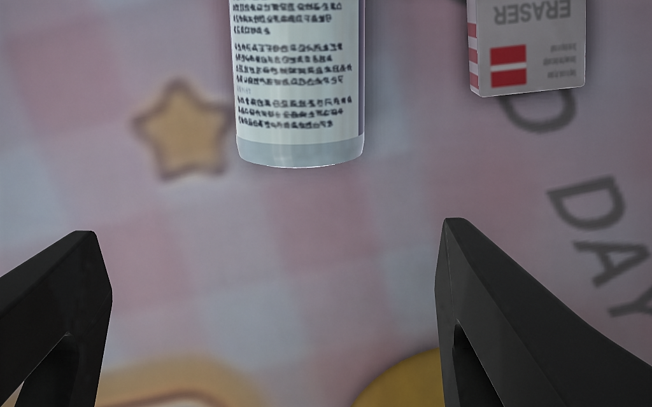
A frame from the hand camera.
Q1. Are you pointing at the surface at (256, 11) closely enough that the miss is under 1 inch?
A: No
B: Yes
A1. B

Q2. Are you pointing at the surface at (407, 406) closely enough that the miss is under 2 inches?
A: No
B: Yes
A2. A

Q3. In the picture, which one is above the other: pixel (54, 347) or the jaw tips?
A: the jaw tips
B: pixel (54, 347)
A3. A

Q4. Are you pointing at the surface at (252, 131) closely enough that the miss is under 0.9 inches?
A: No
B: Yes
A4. B

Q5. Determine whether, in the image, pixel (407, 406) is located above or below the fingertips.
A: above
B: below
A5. B

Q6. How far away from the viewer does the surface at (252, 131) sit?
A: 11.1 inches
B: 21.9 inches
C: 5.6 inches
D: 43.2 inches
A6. C

